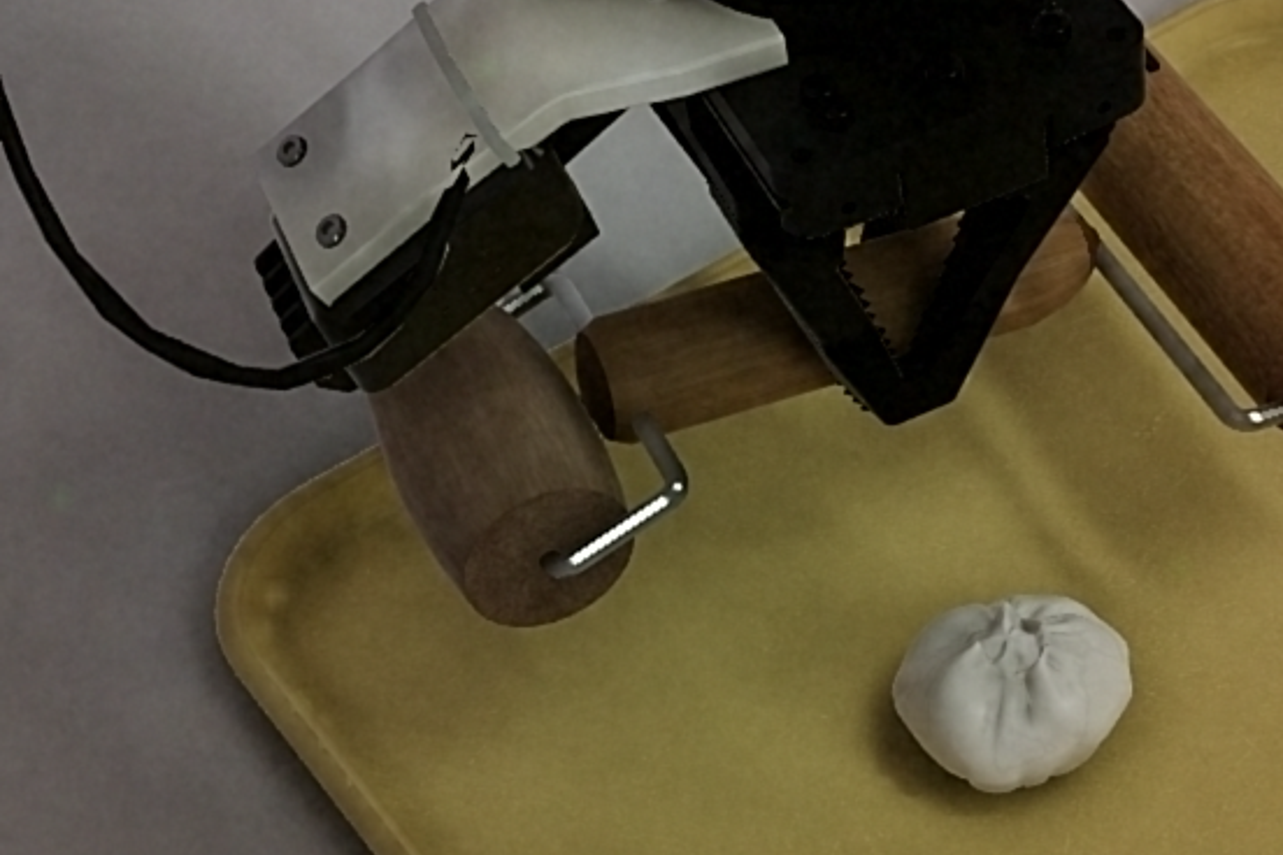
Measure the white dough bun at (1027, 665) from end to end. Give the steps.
Real size ≈ 4.0 cm
Opposite edges: (945, 768), (1078, 603)
Size in pixels = √((1078 - 945)² + (768 - 603)²) = 212 px
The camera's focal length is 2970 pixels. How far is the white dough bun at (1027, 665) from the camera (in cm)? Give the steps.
Depth = focal length · real size / size in pixels = 2970 · 4.0 / 212 = 56.0 cm
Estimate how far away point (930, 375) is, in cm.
54.5
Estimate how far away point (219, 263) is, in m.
0.674
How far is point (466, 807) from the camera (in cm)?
56.0
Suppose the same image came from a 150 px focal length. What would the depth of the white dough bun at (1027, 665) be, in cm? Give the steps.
Depth = focal length · real size / size in pixels = 150 · 4.0 / 212 = 2.8 cm
